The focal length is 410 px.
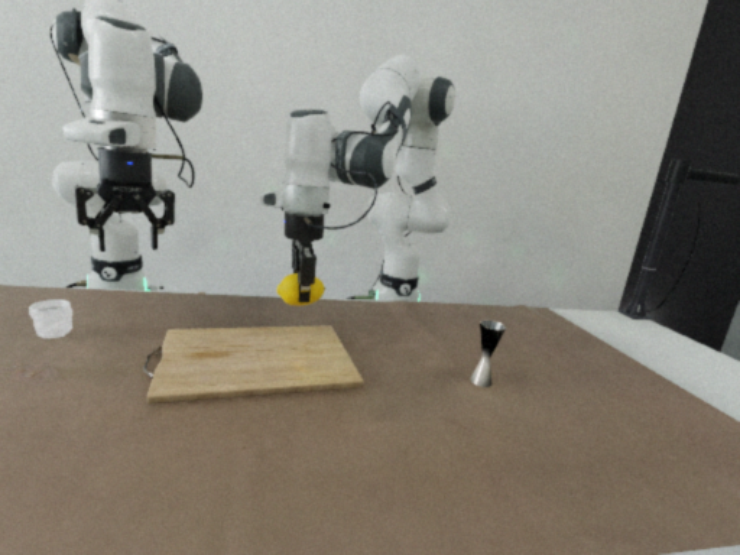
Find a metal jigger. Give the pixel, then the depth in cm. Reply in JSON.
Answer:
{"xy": [487, 334], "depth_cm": 73.5}

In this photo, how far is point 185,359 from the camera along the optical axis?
0.707m

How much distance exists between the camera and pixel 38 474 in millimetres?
458

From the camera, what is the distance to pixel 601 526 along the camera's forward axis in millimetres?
477

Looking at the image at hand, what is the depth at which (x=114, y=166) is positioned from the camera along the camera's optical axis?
638 millimetres

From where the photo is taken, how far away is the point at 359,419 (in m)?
0.621

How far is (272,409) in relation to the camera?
2.039ft

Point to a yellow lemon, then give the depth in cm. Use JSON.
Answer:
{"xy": [289, 291], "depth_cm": 80.1}

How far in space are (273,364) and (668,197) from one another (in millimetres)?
1193

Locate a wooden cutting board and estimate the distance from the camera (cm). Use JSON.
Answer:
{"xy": [203, 357], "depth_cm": 71.9}

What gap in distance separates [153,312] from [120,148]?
1.321ft

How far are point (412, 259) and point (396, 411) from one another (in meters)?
0.666

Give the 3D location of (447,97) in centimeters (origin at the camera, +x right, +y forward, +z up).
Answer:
(19.1, 102.4, 44.5)

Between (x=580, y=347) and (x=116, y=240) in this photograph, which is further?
(x=116, y=240)

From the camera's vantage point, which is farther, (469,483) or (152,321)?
(152,321)

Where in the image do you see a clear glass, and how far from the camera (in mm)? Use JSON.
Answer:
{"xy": [58, 321], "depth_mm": 748}

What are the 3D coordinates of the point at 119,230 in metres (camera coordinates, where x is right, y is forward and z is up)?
(-0.655, 1.081, 0.123)

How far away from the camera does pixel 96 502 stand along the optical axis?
1.420 feet

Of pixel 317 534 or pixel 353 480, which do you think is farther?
pixel 353 480

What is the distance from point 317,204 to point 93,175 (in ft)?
2.166

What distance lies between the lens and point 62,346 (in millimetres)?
732
